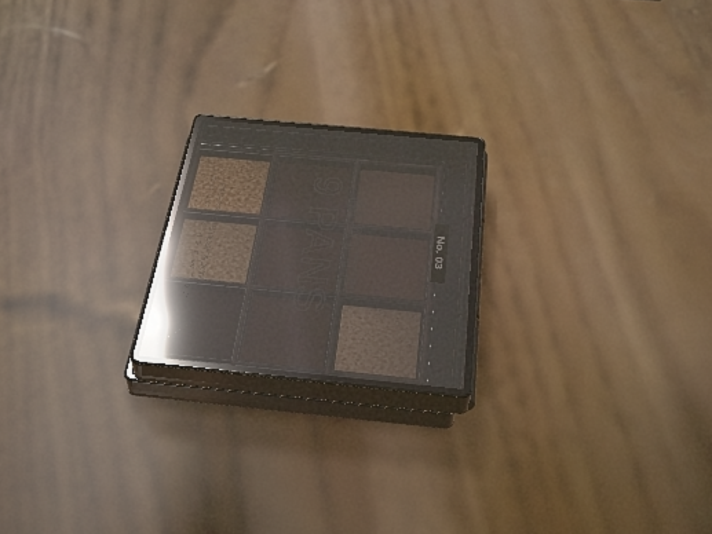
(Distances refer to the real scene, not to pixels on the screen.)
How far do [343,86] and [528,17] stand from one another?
5.5 cm

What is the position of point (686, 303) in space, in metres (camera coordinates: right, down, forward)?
(0.070, 0.008, 0.250)

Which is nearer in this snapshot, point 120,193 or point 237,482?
point 237,482

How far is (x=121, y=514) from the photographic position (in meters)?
0.218

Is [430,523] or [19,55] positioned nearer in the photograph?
[430,523]

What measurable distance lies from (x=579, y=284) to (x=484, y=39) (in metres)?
0.080

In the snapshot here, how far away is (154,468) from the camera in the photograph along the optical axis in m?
0.224

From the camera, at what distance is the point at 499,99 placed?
0.287 meters

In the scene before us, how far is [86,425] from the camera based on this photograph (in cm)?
22.9

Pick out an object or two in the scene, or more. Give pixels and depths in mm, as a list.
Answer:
- eyeshadow palette (255, 307): 231 mm

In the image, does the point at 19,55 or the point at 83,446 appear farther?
the point at 19,55

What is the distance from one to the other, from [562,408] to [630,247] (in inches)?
1.80

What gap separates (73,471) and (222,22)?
13.2 cm

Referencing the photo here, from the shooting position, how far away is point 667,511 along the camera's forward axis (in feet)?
0.724

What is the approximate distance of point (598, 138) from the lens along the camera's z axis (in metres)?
0.279

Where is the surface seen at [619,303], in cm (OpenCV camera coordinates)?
(5.6, 0.8, 25.0)

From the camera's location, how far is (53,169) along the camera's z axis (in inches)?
10.65

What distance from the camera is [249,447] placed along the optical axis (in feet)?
0.745
